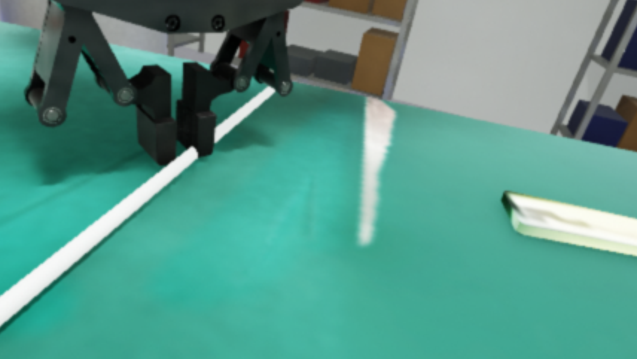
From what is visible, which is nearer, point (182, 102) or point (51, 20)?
point (51, 20)

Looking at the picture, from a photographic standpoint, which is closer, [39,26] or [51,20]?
[51,20]

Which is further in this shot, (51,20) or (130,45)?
(130,45)

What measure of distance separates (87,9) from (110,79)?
0.022 m

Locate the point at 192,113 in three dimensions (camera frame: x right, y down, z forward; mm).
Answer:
(-47, -24, 161)

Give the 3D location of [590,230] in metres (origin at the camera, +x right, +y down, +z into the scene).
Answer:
(0.098, 0.018, 0.168)

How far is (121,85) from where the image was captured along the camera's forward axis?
13.3cm

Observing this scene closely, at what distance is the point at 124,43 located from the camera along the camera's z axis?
438 mm

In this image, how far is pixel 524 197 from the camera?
0.601ft

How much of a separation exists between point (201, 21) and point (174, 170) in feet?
0.165

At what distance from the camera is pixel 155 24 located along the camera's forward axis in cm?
12.8

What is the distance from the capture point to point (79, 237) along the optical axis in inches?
4.34

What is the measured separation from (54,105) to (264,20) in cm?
7.5

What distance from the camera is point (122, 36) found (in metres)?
0.434

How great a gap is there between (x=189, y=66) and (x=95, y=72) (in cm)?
3.1

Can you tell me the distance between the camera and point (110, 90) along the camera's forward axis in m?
0.132

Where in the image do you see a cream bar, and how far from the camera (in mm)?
[616, 237], 167 mm

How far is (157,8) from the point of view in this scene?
0.413 ft
